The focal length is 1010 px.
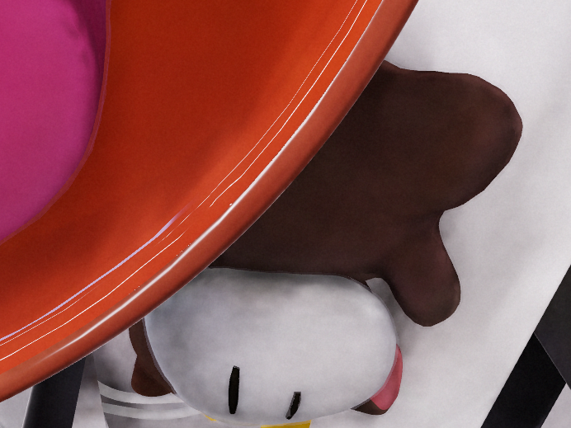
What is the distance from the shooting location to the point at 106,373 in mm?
182

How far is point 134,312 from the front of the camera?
3.50 inches

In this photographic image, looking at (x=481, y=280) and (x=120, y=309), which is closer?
(x=120, y=309)

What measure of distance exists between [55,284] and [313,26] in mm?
33

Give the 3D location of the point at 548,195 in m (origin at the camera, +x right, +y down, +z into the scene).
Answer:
(0.046, -0.003, 0.177)

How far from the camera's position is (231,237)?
87 mm

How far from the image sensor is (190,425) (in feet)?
0.619

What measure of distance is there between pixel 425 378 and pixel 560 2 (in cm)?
7.3

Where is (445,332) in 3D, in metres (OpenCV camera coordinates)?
(0.030, 0.022, 0.187)

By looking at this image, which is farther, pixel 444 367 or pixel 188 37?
pixel 444 367

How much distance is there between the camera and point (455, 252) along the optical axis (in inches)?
7.08

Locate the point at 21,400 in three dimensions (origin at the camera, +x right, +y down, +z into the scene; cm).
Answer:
(-4.4, 3.1, 16.9)

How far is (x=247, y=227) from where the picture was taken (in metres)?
0.087

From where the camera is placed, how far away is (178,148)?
3.59 inches

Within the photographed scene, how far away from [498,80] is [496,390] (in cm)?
6.2

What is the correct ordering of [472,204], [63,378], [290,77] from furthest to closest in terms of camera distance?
[472,204], [63,378], [290,77]

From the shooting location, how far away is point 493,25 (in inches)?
6.43

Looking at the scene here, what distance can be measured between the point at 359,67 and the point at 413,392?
120 millimetres

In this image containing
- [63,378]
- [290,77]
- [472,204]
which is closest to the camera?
[290,77]

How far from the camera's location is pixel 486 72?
166mm

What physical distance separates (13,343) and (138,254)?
1.4cm

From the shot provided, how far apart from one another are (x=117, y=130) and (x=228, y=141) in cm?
1.7

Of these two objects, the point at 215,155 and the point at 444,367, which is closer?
the point at 215,155
